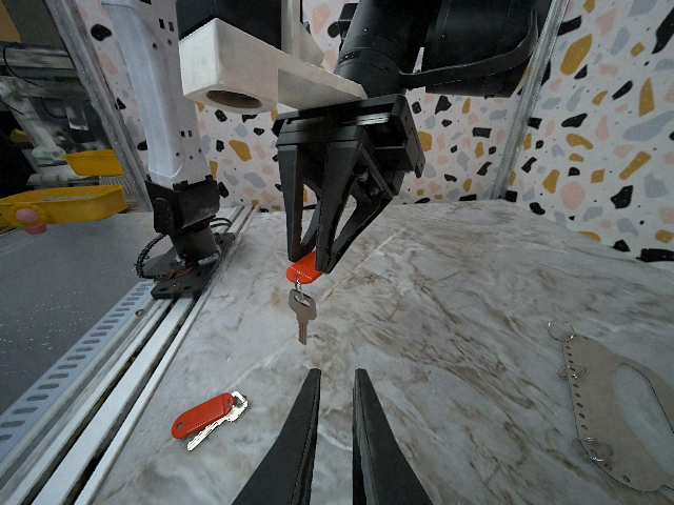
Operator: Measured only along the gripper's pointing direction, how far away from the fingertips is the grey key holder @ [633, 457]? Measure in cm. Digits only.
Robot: 3.3
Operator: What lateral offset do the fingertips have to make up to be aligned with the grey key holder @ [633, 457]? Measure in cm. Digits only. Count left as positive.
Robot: -21.9
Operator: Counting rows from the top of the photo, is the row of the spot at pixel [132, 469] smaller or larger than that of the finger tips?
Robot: larger
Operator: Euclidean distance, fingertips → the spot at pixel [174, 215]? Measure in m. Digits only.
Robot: 0.349
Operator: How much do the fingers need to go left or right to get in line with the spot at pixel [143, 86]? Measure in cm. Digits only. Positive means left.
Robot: +22.4
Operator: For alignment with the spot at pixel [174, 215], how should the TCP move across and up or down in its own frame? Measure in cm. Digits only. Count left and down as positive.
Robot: +23.6, +2.0
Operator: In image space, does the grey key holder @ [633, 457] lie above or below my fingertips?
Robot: below
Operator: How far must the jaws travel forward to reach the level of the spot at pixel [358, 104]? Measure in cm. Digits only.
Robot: 10.1
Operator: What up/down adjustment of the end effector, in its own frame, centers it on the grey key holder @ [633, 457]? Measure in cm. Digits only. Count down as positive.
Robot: +12.7
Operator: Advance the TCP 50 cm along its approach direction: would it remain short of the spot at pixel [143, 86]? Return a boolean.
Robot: false
